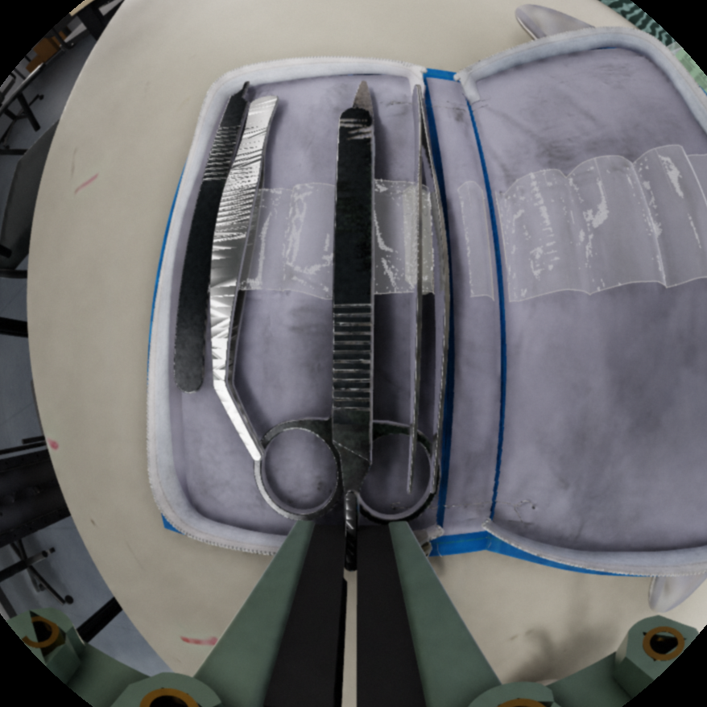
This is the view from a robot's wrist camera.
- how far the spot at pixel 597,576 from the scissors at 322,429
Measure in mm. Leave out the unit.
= 126
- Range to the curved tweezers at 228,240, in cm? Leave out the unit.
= 7
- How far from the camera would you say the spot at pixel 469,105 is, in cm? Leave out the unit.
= 8
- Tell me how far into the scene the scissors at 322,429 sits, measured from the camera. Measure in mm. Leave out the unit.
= 69
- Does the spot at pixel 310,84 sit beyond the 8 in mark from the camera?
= No
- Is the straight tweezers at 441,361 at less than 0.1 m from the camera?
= Yes
